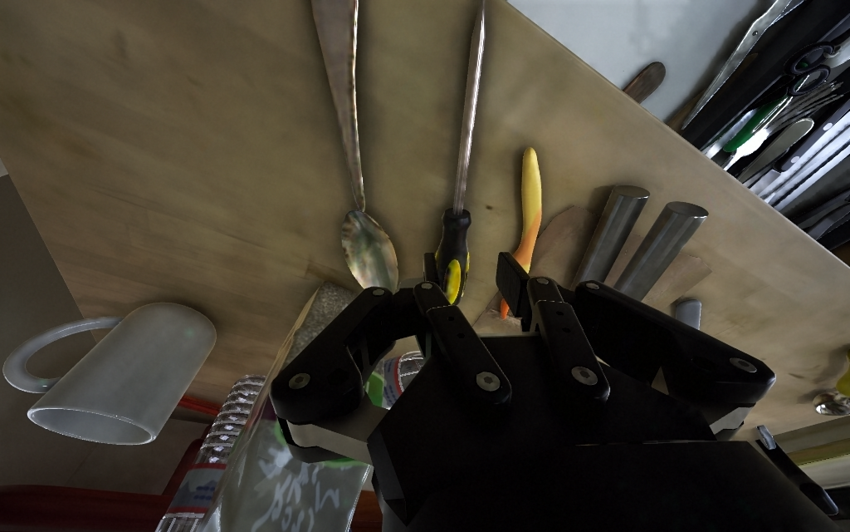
### How far forward, along the gripper's axis, is the white mug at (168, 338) from the tips of the jaws? Measure in centimetres. A rough figure will do. Just the number.
5

### How far forward, along the gripper's axis, is the yellow black screwdriver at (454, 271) from the tips of the jaws? Measure in centimetres. A rough figure will do. Just the number.
3

### How far forward, along the gripper's axis, is the green peeler at (748, 134) from the tips of the jaws? Measure in centimetres. A rough figure will do. Just the number.
18

### How far forward, along the gripper's axis, is the metal spoon at (334, 21) from the tips of the jaws? Measure in centimetres. A rough figure will do. Just the number.
2

### How far forward, along the gripper's axis, is the orange yellow wavy stick at (530, 230) from the tips of the jaws? Measure in centimetres. A rough figure will do. Just the number.
4

